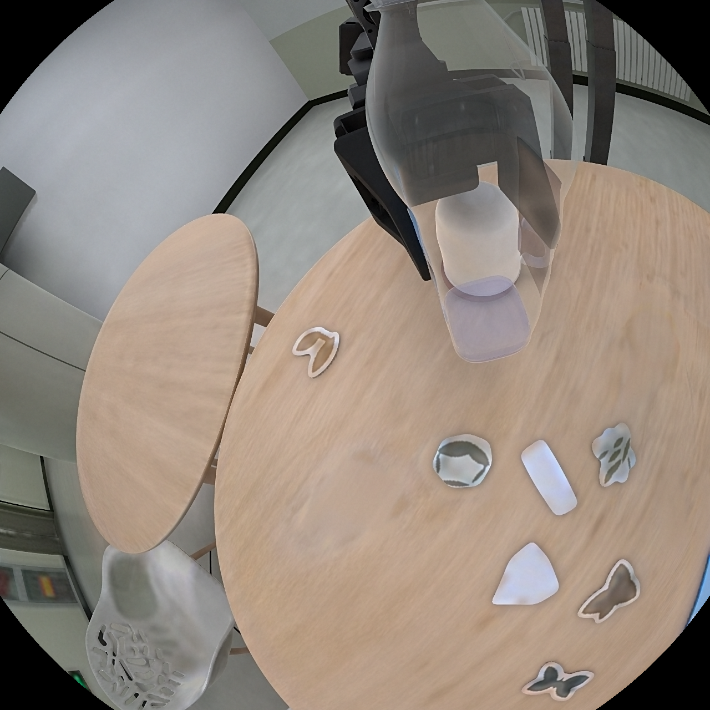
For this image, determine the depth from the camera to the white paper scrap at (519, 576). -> 178 millimetres
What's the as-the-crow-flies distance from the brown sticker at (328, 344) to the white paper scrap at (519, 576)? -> 317 millimetres
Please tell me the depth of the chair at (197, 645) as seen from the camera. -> 554 millimetres
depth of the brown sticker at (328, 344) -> 345 millimetres
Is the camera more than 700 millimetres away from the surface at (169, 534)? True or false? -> False
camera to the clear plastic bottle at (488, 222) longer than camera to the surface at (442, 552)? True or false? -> False
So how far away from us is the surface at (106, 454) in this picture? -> 513 millimetres
